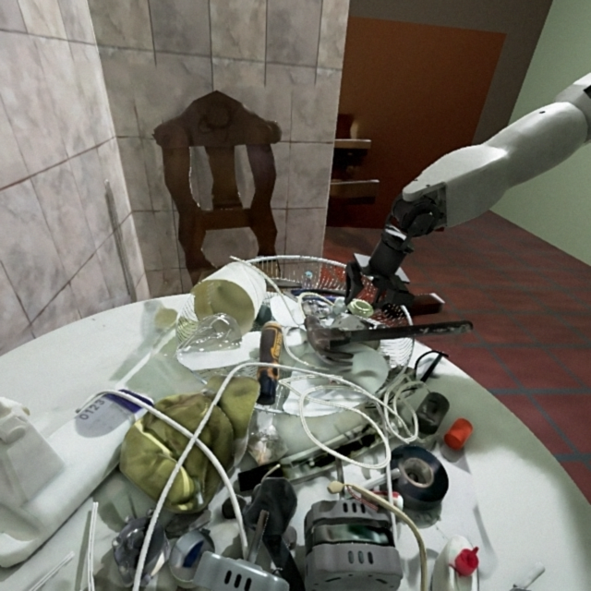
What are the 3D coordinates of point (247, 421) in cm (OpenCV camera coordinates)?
(-5.9, 15.5, 41.5)

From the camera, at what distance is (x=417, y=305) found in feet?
6.627

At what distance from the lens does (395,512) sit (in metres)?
0.331

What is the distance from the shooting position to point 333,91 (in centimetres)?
139.9

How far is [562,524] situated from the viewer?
16.38 inches

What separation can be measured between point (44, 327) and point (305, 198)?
114.9cm

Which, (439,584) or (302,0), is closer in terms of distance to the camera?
(439,584)

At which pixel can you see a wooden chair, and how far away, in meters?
(221, 117), 1.213 meters

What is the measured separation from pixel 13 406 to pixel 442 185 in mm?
623

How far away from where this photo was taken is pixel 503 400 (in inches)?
60.22

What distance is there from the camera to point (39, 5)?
891mm

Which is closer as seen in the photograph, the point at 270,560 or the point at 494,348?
the point at 270,560

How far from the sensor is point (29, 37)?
85.2 centimetres

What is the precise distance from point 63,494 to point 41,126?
0.949 meters

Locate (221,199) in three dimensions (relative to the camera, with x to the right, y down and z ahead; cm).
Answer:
(-29.5, -38.4, 134.6)

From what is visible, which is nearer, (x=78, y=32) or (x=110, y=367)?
(x=110, y=367)

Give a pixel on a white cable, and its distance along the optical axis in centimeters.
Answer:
(164,494), 36.0 centimeters

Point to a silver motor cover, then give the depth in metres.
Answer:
(210, 571), 0.286 metres

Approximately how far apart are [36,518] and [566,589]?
0.558m

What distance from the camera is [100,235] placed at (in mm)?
1208
